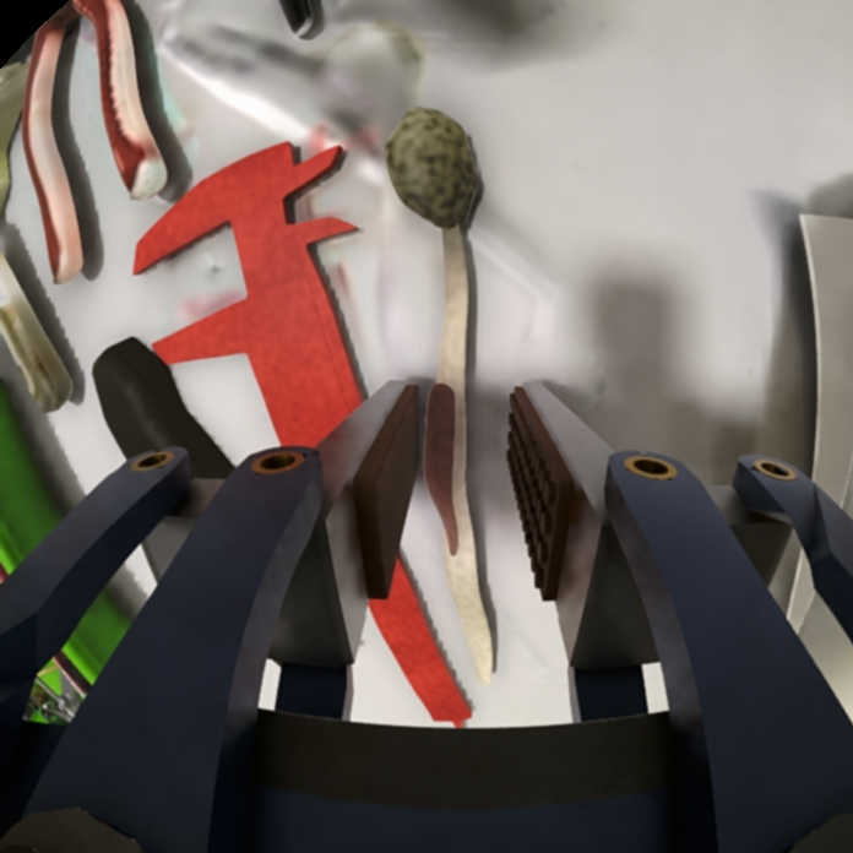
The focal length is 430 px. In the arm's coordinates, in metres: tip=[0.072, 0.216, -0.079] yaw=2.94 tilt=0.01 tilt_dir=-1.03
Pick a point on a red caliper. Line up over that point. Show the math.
Red caliper: at (293, 347)
Going straight down, the gripper lands at: (463, 422)
Gap right in the picture ≈ -0.045 m
Gap up in the picture ≈ 0.019 m
Picture right, in the arm's axes = (cos(yaw), sin(yaw)) = (cos(2.94), sin(2.94)) = (-0.980, 0.200)
Picture up, in the arm's axes = (-sin(yaw), cos(yaw)) = (-0.200, -0.980)
Move = gap right * picture right + gap up * picture up = -0.045 * (-0.980, 0.200) + 0.019 * (-0.200, -0.980) = (0.040, -0.028) m
Target = tip + move = (0.072, 0.216) + (0.040, -0.028) = (0.112, 0.188) m
Length of the move = sqrt(0.040^2 + (-0.028)^2) = 0.049 m
Already lined up (within 0.02 m)? 0.049 >= 0.02, so no
